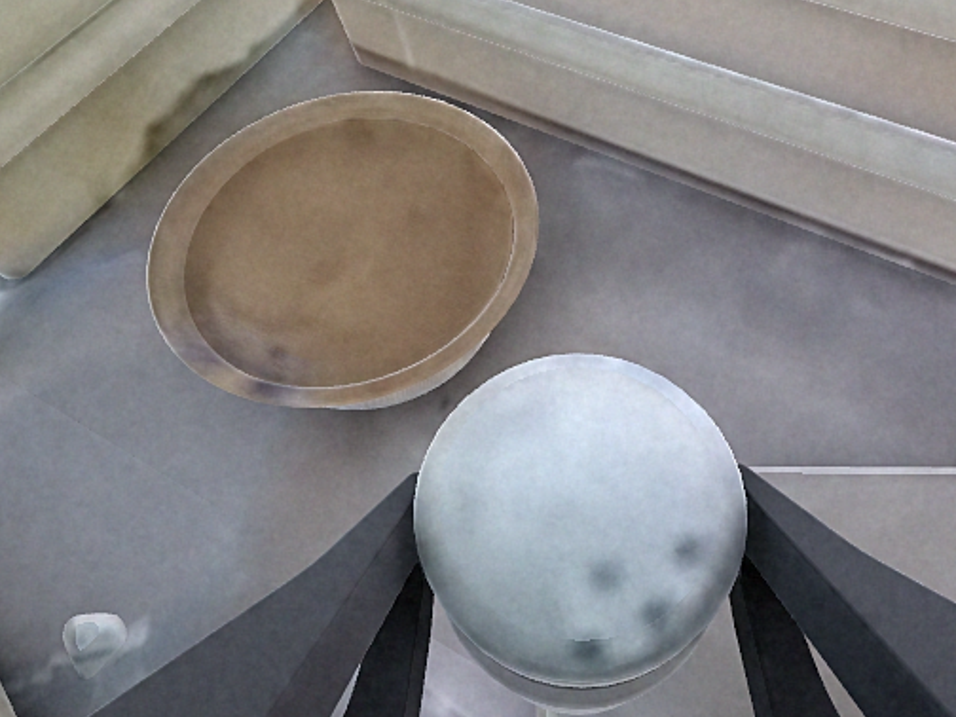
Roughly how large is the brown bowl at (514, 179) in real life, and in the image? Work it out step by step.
Real size ≈ 15.2 cm
Edges: (149, 250), (536, 250)
Size in pixels = 536 − 149 = 387 px
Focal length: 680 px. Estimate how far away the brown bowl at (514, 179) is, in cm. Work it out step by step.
Distance from the camera = focal length × real size / size in pixels = 680 × 15.2 / 387 = 26.7 cm
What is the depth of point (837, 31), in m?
0.234
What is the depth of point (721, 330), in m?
0.304
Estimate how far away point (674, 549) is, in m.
0.087
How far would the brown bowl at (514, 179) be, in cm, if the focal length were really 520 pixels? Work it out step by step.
Distance from the camera = focal length × real size / size in pixels = 520 × 15.2 / 387 = 20.4 cm
